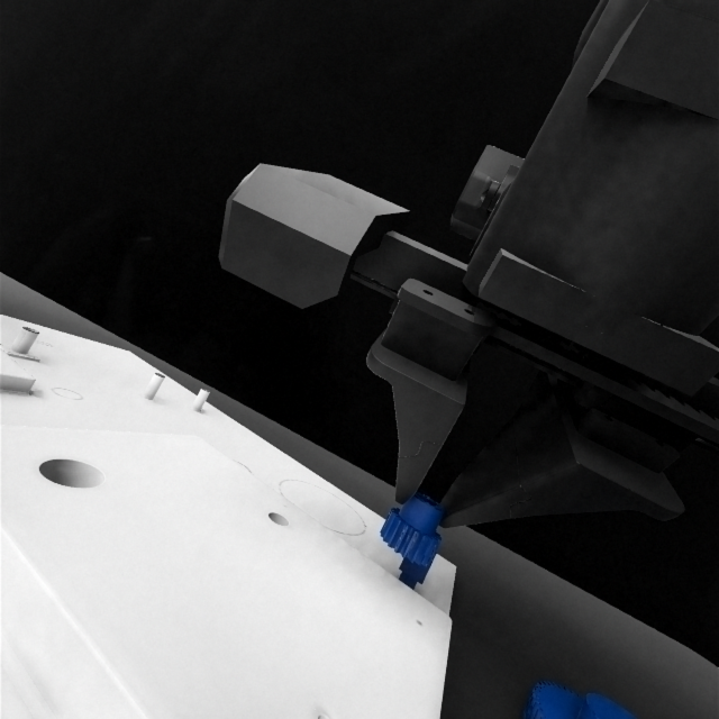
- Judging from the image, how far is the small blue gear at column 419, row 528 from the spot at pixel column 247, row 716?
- 81 mm
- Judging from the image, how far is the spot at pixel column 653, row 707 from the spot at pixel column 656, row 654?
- 137 mm
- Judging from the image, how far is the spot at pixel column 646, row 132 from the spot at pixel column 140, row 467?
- 168 mm
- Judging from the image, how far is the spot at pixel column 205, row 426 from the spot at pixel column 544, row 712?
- 240 mm
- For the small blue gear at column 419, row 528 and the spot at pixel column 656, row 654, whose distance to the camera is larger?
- the spot at pixel column 656, row 654
